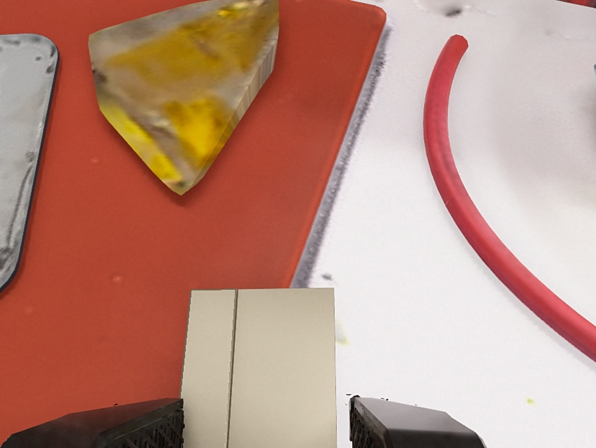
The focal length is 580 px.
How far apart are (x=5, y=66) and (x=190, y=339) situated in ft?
0.335

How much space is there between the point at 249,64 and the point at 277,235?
4.1cm

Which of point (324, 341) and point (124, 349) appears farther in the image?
point (124, 349)

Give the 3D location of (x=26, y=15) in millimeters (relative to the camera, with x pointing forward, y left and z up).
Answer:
(153, 71, 54)

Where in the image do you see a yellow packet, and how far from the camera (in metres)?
(196, 79), 0.131 metres

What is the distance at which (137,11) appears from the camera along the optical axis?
15.3 cm

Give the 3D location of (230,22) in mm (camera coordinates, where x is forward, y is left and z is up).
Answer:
(138, 16, 48)

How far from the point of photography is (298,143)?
0.130m

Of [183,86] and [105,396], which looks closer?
[105,396]

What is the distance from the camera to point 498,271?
0.368ft

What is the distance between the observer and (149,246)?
0.117 meters

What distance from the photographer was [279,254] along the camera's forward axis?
0.380 feet

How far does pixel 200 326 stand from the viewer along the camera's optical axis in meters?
0.076

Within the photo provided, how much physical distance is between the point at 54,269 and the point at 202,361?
55 mm

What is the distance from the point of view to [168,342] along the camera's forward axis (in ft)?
0.351

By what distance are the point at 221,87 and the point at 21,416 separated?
7.6 centimetres

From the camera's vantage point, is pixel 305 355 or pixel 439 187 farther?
pixel 439 187

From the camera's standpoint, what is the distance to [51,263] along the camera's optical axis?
0.115 metres
